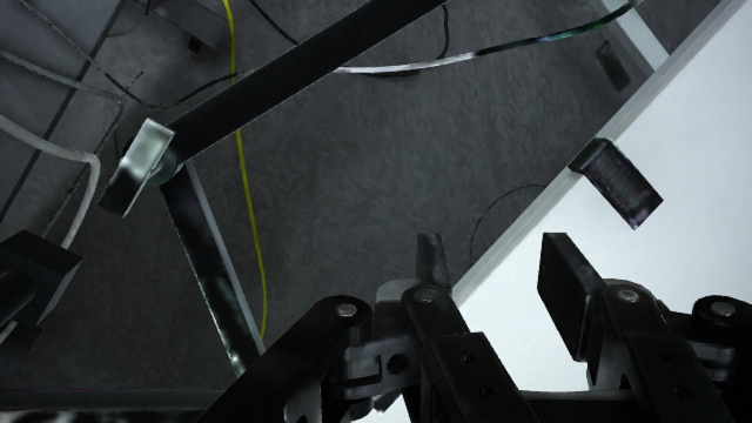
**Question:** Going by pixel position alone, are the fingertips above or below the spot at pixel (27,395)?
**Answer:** Above.

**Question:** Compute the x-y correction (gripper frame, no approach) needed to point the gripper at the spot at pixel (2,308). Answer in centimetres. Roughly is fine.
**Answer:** Left 33 centimetres, down 15 centimetres.

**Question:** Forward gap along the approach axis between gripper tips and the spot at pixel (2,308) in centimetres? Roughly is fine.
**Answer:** 21 centimetres.

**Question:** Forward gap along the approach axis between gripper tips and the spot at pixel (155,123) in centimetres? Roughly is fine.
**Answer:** 5 centimetres.

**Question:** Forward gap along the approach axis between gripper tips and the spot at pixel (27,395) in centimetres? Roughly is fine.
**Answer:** 9 centimetres.

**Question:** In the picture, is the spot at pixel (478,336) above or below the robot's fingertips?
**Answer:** Below.

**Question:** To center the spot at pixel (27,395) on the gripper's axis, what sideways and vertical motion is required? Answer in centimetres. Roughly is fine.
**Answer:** Left 24 centimetres, down 14 centimetres.

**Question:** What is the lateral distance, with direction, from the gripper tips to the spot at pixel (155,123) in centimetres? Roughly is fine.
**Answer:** Left 12 centimetres.

